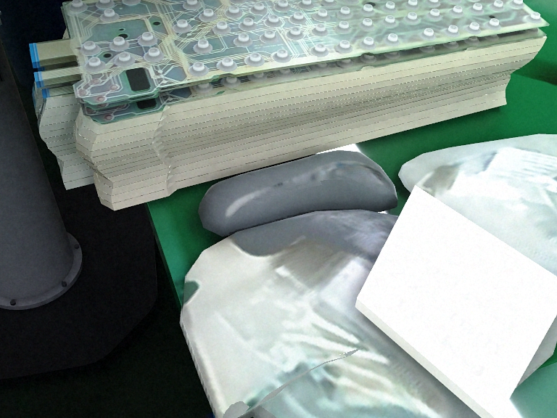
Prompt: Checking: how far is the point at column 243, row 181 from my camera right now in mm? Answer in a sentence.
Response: I'd say 417 millimeters.

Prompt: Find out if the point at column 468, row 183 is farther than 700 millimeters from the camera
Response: no

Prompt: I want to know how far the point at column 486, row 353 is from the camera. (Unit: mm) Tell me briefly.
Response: Close to 327 millimeters.

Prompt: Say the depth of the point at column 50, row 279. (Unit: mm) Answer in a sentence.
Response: I'd say 1228 millimeters.

